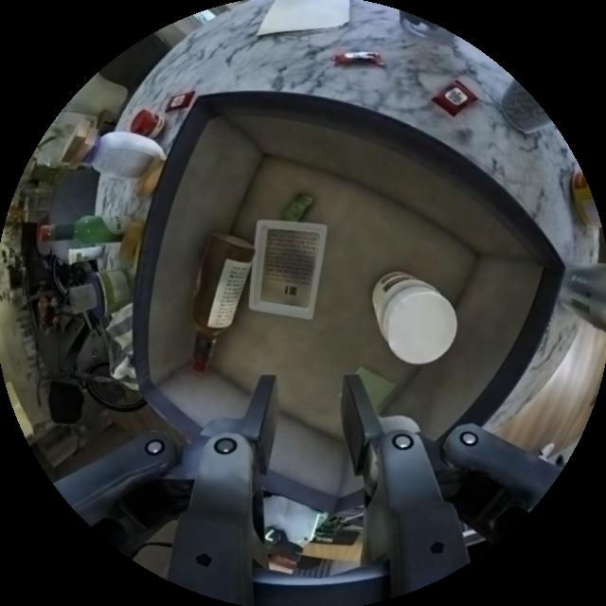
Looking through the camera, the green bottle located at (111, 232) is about 23.6 cm away.
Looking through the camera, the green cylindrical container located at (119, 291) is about 28.3 cm away.
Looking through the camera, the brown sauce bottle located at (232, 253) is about 18.5 cm away.
